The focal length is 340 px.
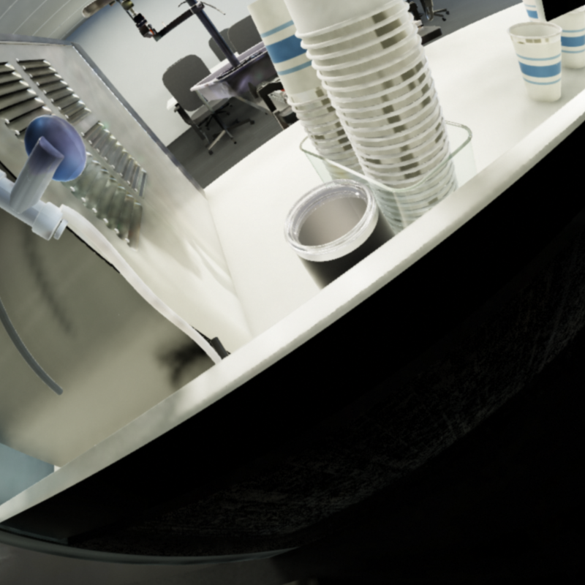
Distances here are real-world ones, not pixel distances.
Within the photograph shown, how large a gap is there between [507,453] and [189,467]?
971 millimetres

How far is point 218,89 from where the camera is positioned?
1.082m

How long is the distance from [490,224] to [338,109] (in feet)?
0.474

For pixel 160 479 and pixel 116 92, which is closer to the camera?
pixel 160 479

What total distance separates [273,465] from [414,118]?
0.340 metres

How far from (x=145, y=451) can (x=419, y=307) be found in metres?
0.249

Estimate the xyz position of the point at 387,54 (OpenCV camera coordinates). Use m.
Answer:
(0.061, -0.155, 0.174)

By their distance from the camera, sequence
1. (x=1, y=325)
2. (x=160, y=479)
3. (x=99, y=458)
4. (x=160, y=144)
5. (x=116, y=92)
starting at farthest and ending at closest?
(x=160, y=144) → (x=116, y=92) → (x=160, y=479) → (x=99, y=458) → (x=1, y=325)

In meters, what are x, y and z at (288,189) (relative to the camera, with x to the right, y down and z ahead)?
(-0.007, -0.174, 0.545)

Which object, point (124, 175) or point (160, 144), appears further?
point (160, 144)

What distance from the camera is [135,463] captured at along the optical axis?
0.250 metres

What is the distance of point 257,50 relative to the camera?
1208 millimetres

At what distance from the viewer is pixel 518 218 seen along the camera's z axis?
0.220 meters

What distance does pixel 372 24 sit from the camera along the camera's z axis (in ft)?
0.515

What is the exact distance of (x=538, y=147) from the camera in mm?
195

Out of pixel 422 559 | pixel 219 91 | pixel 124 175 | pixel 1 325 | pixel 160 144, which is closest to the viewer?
pixel 1 325

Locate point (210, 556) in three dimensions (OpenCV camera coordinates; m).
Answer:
(-0.206, 0.660, 0.639)

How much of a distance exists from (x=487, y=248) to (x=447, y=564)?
102.0cm

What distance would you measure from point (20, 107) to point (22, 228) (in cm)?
12.2

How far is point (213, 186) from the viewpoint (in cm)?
71.9

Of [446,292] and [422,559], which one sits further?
[422,559]

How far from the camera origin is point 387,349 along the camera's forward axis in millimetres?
258

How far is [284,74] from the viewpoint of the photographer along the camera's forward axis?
0.905ft
